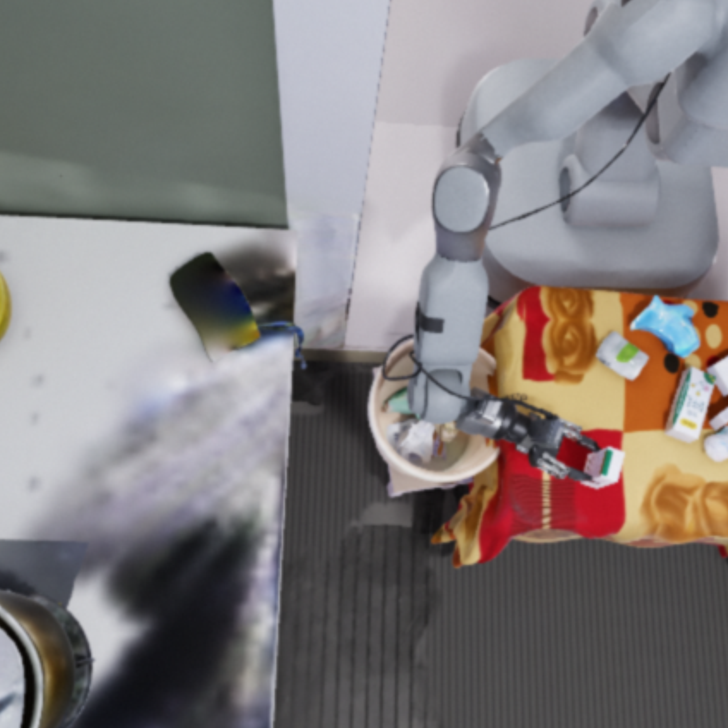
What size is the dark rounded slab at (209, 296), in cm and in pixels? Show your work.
True size ≈ 15.5 cm
Edges: (189, 260), (239, 350)
Apparent size = √((239 - 189)² + (350 - 260)²) = 103 px
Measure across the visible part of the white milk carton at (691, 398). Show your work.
True size ≈ 12.8 cm
Edges: (680, 439), (700, 371)
Apparent size = √((700 - 680)² + (439 - 371)²) = 71 px
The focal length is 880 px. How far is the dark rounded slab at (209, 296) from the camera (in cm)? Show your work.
Depth = focal length · true size / apparent size = 880 · 15.5 / 103 = 132.4 cm
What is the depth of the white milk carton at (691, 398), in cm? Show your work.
Depth = focal length · true size / apparent size = 880 · 12.8 / 71 = 158.6 cm
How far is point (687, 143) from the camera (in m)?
1.346
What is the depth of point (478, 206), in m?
1.230
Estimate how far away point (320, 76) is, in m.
0.967
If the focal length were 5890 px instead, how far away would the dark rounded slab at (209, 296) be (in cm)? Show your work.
Depth = focal length · true size / apparent size = 5890 · 15.5 / 103 = 886.4 cm
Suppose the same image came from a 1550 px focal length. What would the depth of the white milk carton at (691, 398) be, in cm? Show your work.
Depth = focal length · true size / apparent size = 1550 · 12.8 / 71 = 279.4 cm
